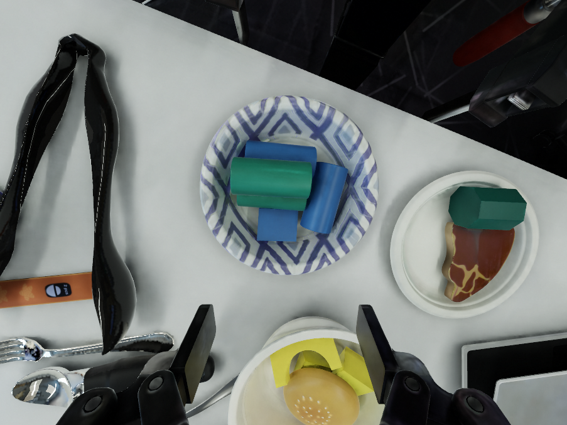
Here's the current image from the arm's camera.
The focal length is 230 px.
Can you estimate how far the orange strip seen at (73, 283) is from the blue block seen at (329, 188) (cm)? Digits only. 26.0
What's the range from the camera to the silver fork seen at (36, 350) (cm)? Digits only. 23.9
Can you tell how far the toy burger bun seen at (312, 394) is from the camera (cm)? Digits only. 21.7
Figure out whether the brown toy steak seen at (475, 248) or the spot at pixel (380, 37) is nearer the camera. brown toy steak seen at (475, 248)
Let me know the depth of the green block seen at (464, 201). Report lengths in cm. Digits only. 21.1
